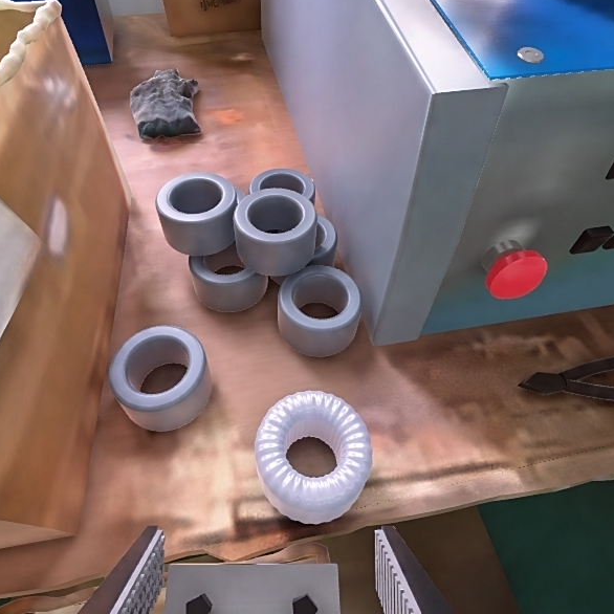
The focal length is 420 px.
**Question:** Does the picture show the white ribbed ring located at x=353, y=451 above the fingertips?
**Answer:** yes

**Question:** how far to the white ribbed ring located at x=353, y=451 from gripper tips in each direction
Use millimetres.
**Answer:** right: 43, up: 22 and forward: 47

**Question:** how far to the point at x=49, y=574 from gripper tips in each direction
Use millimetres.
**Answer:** left: 120, down: 44 and forward: 52

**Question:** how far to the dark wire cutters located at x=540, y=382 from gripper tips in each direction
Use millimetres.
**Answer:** right: 182, up: 48 and forward: 107

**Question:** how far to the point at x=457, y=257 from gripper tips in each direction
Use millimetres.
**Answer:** right: 112, up: 130 and forward: 68

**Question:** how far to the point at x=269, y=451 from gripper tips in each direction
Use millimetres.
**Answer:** left: 2, up: 22 and forward: 46

